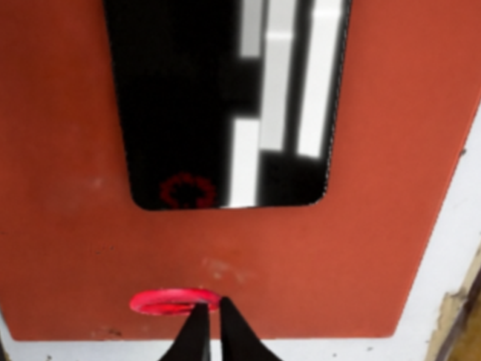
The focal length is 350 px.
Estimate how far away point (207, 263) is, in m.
0.165
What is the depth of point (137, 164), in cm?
13.0
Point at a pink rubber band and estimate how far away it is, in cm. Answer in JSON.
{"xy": [155, 308], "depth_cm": 10.9}
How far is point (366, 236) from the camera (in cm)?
15.9
